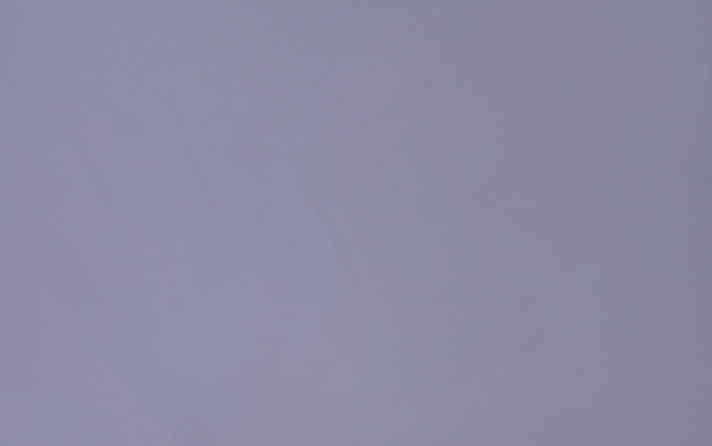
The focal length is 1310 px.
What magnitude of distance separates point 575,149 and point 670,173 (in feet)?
0.16

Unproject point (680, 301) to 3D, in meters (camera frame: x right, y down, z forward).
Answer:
(0.148, 0.036, 0.604)

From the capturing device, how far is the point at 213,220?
527mm

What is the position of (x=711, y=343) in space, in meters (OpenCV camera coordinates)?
(0.164, 0.055, 0.612)

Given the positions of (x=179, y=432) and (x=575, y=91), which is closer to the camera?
(x=179, y=432)

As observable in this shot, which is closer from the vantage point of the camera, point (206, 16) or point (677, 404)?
point (206, 16)

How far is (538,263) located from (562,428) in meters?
0.08

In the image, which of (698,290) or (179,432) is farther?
(698,290)

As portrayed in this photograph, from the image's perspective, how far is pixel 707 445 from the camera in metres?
0.62

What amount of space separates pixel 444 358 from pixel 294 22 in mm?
158

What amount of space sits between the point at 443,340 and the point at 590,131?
0.370 ft

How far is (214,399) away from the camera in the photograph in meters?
0.53

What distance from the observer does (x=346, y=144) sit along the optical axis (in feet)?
1.78

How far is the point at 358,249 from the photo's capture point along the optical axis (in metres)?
0.55

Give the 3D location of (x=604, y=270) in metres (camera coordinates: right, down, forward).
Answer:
(0.111, 0.021, 0.589)

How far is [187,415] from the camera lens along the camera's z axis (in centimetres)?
53.1

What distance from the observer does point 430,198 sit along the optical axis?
0.56 m

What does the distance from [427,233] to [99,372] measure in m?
0.15

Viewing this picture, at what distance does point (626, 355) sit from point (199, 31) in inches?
9.54

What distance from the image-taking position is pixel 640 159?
0.59 m

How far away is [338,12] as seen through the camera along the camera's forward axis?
536 mm
